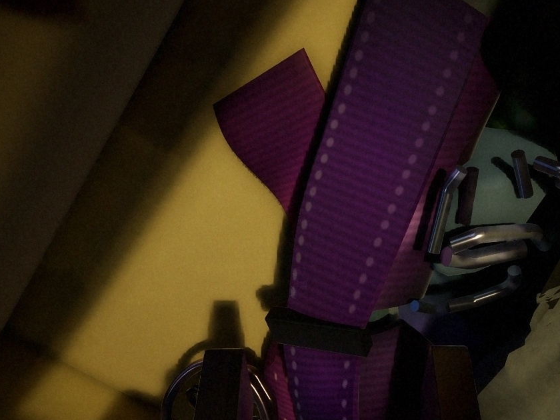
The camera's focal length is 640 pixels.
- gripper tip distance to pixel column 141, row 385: 11.6cm
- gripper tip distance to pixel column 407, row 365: 2.3cm
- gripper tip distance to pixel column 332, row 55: 6.8cm
